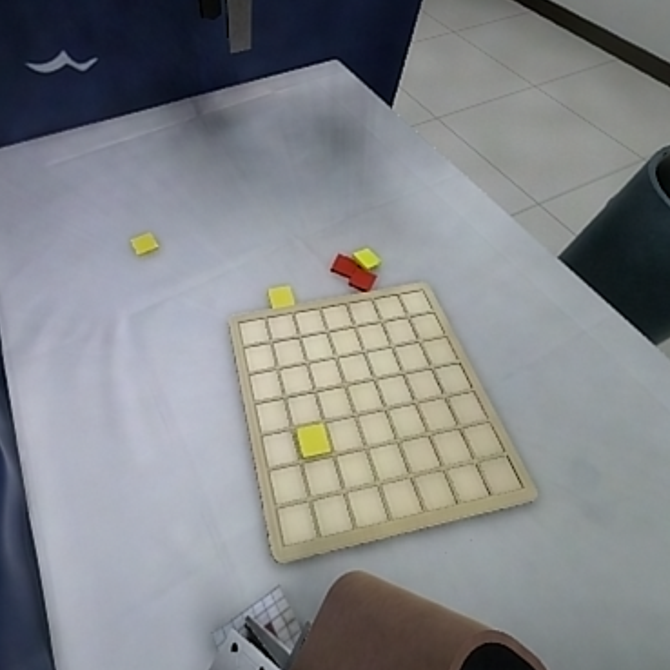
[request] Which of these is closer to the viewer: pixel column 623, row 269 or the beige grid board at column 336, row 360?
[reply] Between pixel column 623, row 269 and the beige grid board at column 336, row 360, the one more in the foreground is the beige grid board at column 336, row 360.
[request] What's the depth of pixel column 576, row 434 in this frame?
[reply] The depth of pixel column 576, row 434 is 0.435 m.
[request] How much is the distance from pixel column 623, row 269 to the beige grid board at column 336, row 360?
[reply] Pixel column 623, row 269 and the beige grid board at column 336, row 360 are 0.392 m apart.
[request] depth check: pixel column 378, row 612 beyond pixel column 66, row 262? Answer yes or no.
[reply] no
